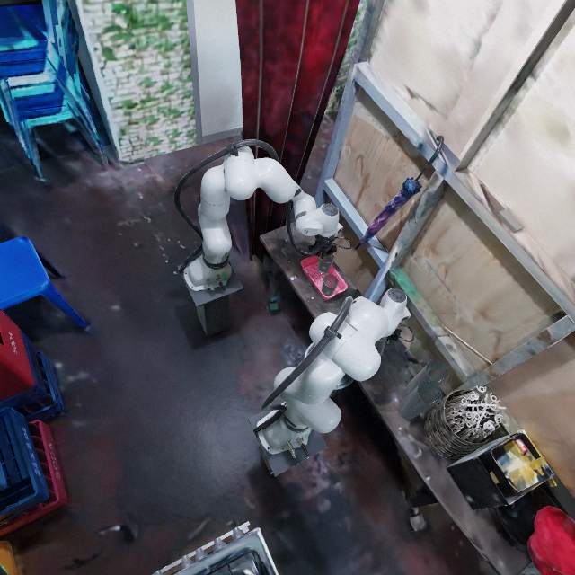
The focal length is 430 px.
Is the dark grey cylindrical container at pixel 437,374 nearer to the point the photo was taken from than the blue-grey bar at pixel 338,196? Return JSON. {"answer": true}
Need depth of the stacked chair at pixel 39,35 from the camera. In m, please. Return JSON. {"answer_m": 2.23}
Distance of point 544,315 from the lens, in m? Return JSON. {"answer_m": 1.37}
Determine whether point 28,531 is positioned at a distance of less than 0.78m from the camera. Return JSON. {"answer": false}
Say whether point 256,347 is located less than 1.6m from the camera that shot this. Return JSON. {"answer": false}
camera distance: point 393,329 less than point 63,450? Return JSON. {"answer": true}
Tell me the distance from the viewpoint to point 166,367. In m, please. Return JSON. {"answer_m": 2.29}
